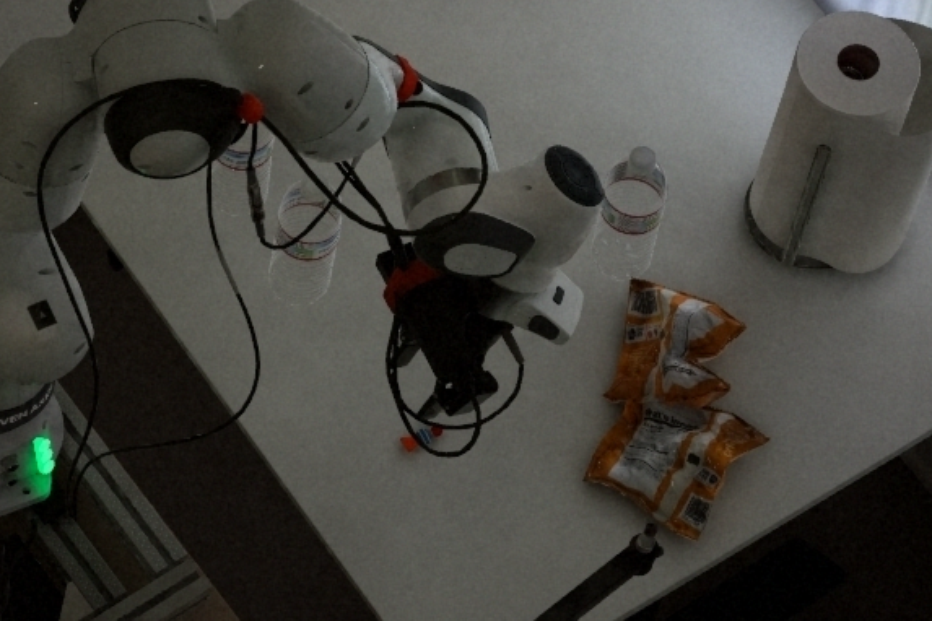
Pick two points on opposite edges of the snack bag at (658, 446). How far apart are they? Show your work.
True size ≈ 12.5 cm
Edge pixels: (616, 423), (723, 483)
Apparent size = √((723 − 616)² + (483 − 423)²) = 123 px
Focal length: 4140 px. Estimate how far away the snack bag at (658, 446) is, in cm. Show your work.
Distance from the camera = focal length × true size ÷ apparent size = 4140 × 12.5 ÷ 123 = 420.7 cm
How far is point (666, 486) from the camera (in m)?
4.065
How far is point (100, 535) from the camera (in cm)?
407.1
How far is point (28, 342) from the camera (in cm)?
370.0
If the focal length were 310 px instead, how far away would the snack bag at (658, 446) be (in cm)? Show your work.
Distance from the camera = focal length × true size ÷ apparent size = 310 × 12.5 ÷ 123 = 31.5 cm
